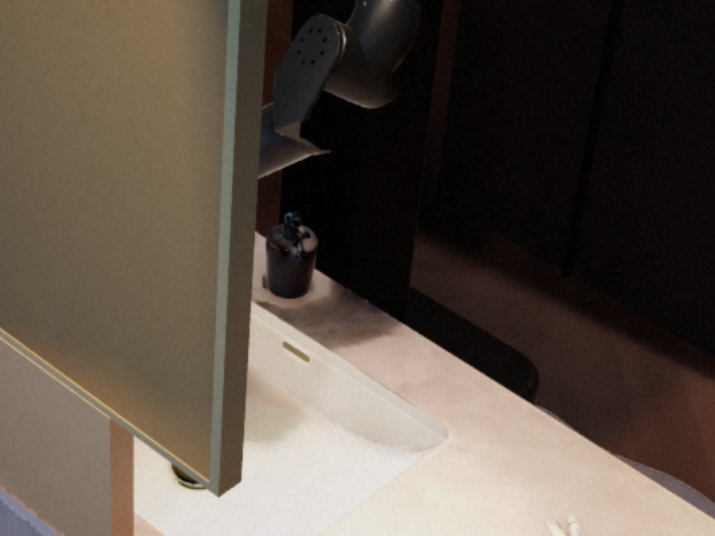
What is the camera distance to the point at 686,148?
349.5 cm

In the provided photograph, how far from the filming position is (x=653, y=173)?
3.58 metres

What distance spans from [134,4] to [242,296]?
287 mm

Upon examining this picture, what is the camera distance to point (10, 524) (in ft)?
7.16

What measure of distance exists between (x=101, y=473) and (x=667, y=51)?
177.4 cm

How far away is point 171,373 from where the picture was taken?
1.82 metres

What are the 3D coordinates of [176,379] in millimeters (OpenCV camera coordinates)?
(-176, 109, 1816)

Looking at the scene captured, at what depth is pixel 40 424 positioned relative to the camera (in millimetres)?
2035

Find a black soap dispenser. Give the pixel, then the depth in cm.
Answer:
[293,267], 243.0 cm

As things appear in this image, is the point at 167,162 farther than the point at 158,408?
No

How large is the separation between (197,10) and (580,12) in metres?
2.07

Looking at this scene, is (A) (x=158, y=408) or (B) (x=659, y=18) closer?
(A) (x=158, y=408)

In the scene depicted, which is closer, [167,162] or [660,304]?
[167,162]

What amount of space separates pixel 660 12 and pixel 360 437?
4.329 feet

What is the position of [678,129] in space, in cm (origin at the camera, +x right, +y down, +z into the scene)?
(59.8, -25.9, 348.9)

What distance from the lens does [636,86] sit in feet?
11.52

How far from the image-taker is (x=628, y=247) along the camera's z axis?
3.70 metres

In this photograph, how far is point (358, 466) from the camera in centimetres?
239.1
